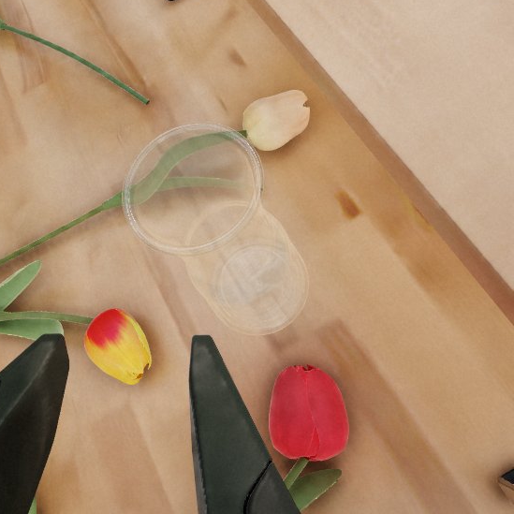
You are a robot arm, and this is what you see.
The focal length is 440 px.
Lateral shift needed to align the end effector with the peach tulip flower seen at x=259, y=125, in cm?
4.6 cm right, more or less.
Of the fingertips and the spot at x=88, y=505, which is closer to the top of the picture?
The fingertips are nearer the top of the picture than the spot at x=88, y=505.
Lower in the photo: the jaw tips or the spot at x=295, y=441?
In the photo, the spot at x=295, y=441 appears lower than the jaw tips.
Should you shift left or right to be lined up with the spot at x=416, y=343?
Confirmed: right.
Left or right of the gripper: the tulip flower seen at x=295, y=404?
I'd say right.
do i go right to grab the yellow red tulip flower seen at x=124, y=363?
Nope.
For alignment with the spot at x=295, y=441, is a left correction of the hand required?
Nope.
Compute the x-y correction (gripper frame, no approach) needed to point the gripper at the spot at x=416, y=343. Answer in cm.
The alignment correction needed for the spot at x=416, y=343 in the gripper's frame is 12.4 cm right and 9.6 cm down.
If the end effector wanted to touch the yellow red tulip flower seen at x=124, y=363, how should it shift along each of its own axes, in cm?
Shift 3.0 cm left, 11.1 cm down and 9.9 cm forward.
